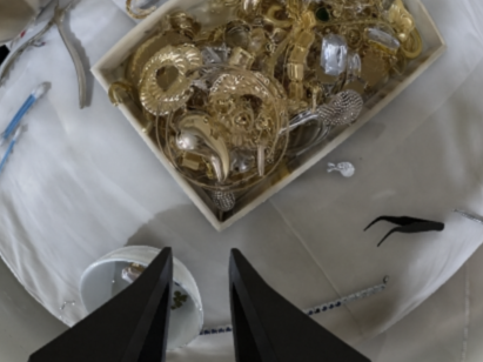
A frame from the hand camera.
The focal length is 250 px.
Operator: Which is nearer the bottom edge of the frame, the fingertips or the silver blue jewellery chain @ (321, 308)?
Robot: The silver blue jewellery chain @ (321, 308).
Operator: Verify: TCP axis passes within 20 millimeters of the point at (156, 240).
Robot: No.
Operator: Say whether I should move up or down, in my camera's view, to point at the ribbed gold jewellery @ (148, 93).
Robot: Up.
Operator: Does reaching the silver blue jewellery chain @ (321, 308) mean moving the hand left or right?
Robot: Right.
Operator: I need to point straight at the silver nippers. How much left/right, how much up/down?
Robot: Left: 102 millimeters and up: 131 millimeters.
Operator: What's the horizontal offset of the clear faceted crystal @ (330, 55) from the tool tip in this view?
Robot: Right: 73 millimeters.
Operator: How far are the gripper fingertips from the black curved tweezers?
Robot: 174 millimeters.
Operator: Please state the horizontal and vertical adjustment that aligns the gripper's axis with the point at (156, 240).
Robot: Left: 33 millimeters and down: 34 millimeters.
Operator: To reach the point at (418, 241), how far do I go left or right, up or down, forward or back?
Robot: Right: 186 millimeters, down: 42 millimeters and forward: 32 millimeters.
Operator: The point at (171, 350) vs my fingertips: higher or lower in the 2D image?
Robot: Lower.
